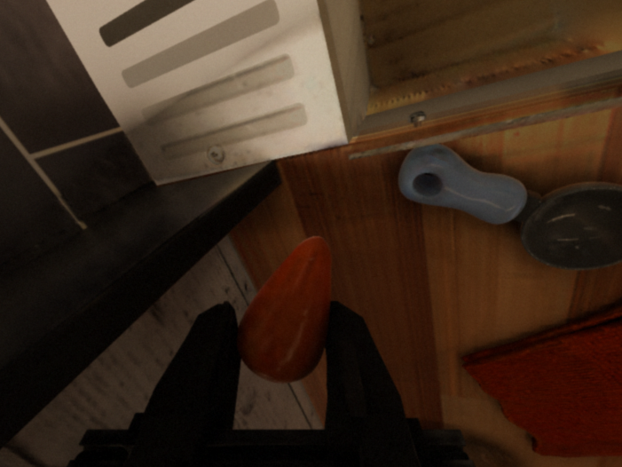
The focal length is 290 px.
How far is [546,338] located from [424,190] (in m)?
0.106

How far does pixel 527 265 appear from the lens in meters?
0.133

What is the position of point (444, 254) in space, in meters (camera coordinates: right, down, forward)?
(0.064, 0.010, 0.141)

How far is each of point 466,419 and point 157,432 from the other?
22.0 centimetres

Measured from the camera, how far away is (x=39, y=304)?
71 millimetres

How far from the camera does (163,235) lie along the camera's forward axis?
8.8 cm

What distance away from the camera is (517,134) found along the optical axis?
0.107m

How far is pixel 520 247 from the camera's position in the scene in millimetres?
129

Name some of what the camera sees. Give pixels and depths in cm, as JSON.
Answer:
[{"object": "carrot", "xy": [281, 328], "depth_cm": 8.9}]

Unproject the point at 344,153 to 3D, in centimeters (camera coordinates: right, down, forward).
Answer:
(1.4, -3.5, 12.8)

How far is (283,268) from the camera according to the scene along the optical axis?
0.093 m

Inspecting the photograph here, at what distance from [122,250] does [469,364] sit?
0.602ft

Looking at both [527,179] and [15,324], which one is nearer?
[15,324]

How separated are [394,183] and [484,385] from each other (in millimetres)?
136

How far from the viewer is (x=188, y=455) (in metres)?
0.063

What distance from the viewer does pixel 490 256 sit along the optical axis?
5.32 inches

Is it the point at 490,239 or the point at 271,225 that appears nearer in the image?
the point at 490,239

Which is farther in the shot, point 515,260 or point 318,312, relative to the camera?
point 515,260
